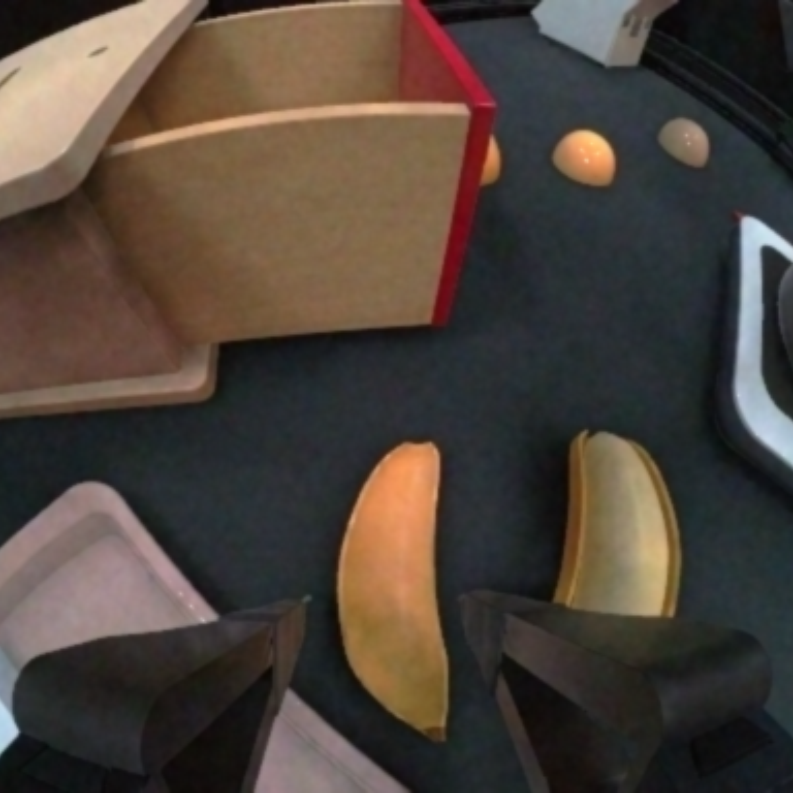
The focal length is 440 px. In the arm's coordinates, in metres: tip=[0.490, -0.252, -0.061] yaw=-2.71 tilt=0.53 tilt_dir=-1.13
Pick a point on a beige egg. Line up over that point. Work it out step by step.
Beige egg: pixel (684, 139)
Where the gripper would land: (382, 604)
Offset right in the image ≈ 0.227 m
Offset up in the image ≈ 0.274 m
Image right, in the arm's axes = (cos(yaw), sin(yaw)) = (cos(-2.71), sin(-2.71)) = (-0.908, -0.418)
Image up, in the arm's axes = (-sin(yaw), cos(yaw)) = (0.418, -0.908)
Move = offset right * image right + offset up * image up = 0.227 * (-0.908, -0.418) + 0.274 * (0.418, -0.908) = (-0.092, -0.344) m
New position = tip + move = (0.490, -0.252) + (-0.092, -0.344) = (0.398, -0.596) m
Length of the move = sqrt((-0.092)^2 + (-0.344)^2) = 0.356 m
Lined up already (within 0.02 m)? 0.356 >= 0.02, so no
